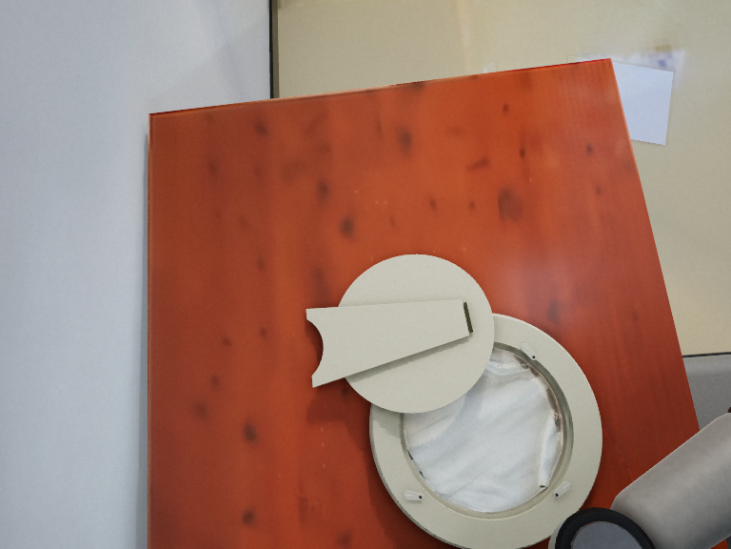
The beige round backing board seen at (404, 356) lies at roughly 50.5cm from the camera.
The camera sees pixel (556, 384) at a depth of 50.5cm.
The straight-line distance between pixel (521, 545) and pixel (721, 456) is 21.8cm.
Of pixel (721, 456) and pixel (570, 399), the one farther from the camera is pixel (570, 399).
Along the camera's viewing axis, pixel (513, 532) is 47.3cm out.
Taking depth into account, the beige round backing board seen at (404, 356) and pixel (570, 399) are 17.6cm apart.
Ranking pixel (521, 545) and pixel (648, 119) by depth, the farther comes out as pixel (648, 119).
The range from the camera to pixel (487, 541) is 47.2cm.
